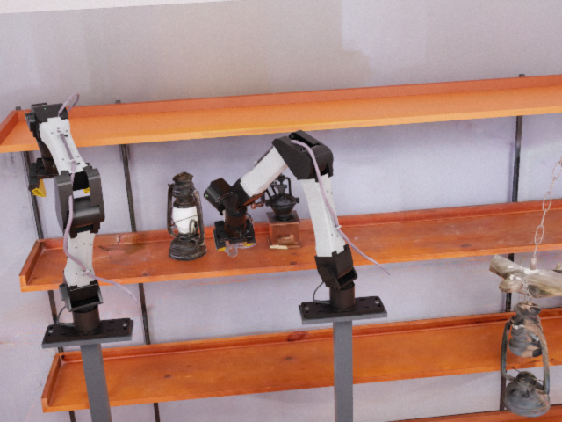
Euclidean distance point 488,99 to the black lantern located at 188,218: 0.92 meters
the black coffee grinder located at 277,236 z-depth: 2.36 meters
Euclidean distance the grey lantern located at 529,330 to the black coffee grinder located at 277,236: 0.78 meters
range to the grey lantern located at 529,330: 2.21 meters
